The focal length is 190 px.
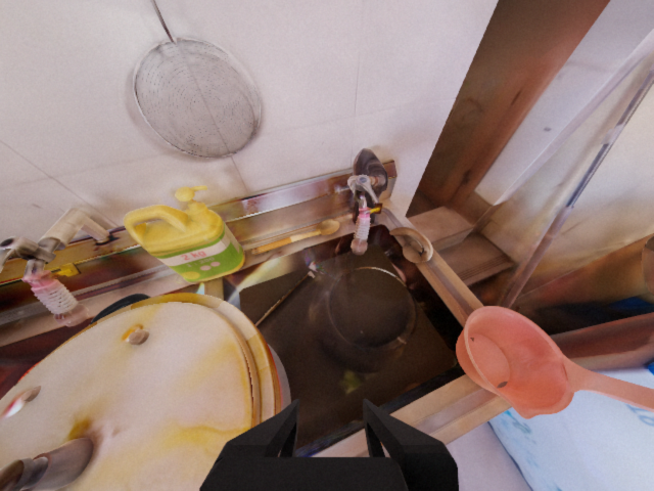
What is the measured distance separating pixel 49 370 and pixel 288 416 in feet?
0.97

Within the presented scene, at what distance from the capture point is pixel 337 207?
0.61m

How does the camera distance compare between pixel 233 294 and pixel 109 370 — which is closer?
pixel 109 370

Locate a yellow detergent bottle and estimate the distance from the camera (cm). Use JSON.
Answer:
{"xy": [193, 257], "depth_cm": 42.7}

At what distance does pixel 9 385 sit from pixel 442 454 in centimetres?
94.9

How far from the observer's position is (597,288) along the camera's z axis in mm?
731

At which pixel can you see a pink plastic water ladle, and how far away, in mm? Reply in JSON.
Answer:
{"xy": [521, 364], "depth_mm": 363}

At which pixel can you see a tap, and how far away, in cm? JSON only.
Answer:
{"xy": [72, 312], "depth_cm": 34.9}

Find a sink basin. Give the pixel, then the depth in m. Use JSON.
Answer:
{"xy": [440, 317], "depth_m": 0.490}

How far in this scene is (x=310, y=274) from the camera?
625 mm

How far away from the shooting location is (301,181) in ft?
1.77

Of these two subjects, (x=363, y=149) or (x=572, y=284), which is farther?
(x=572, y=284)

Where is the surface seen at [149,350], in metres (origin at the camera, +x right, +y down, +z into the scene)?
(-0.195, 0.115, 0.213)

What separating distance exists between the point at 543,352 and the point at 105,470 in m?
0.58

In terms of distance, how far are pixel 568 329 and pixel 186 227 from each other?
1408mm

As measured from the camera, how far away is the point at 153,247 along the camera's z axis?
15.04 inches

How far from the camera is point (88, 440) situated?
166mm

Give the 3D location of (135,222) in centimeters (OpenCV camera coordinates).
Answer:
(-35.0, -4.2, 35.2)

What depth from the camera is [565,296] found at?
0.84 metres

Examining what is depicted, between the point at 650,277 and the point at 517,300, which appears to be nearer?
the point at 650,277

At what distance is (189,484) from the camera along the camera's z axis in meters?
0.16
